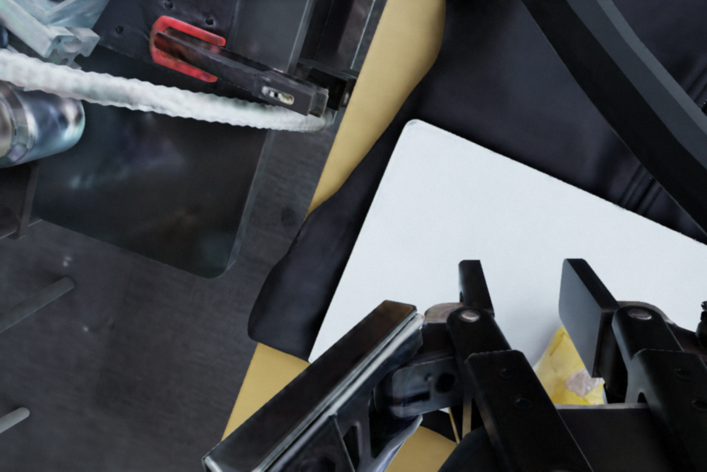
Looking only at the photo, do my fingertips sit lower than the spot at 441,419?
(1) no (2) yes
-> 1
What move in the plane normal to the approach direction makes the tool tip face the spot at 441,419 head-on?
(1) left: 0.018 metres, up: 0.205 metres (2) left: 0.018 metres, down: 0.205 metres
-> 2
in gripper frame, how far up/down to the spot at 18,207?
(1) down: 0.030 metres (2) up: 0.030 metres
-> 1
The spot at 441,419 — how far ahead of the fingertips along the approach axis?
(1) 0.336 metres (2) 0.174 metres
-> 2
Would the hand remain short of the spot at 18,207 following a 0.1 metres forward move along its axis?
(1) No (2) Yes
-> 2
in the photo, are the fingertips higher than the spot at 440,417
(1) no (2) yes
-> 2
